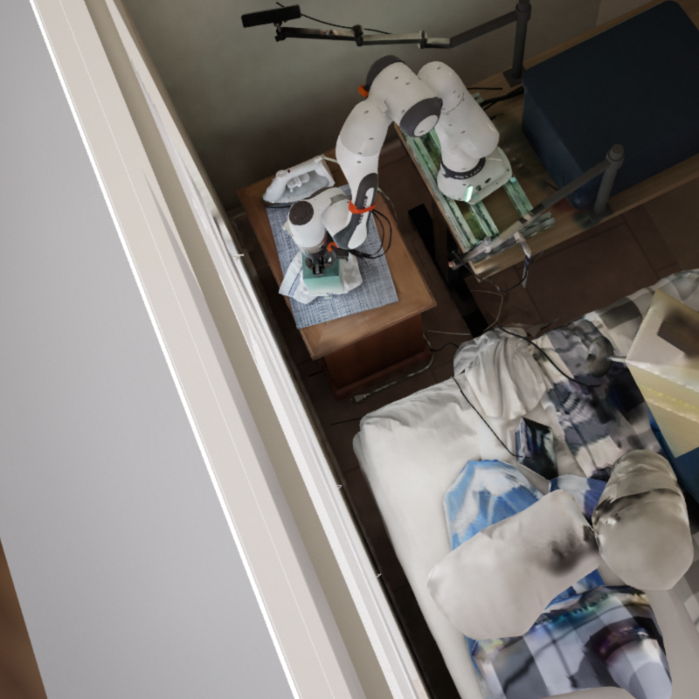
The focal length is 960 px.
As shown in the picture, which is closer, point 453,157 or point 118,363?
point 118,363

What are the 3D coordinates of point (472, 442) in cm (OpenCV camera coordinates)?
(36.1, 27.3, 280.7)

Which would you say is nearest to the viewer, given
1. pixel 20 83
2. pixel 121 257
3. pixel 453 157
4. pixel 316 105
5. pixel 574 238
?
pixel 121 257

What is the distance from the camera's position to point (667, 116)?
2.708 m

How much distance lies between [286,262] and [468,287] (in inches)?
34.22

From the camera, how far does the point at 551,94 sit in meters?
2.773

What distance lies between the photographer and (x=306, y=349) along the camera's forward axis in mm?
3637

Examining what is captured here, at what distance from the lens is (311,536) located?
1083 mm

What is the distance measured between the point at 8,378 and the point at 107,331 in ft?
0.552

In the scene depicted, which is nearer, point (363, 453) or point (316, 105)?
point (363, 453)

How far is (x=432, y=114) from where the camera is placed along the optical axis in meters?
2.303

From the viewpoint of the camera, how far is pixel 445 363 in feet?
11.677

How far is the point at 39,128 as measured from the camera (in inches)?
63.68

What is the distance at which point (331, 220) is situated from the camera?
2.575 meters

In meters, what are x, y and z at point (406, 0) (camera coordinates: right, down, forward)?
(0.184, -1.121, 3.128)

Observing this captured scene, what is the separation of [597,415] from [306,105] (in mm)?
1500

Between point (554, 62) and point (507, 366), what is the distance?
2.920 ft
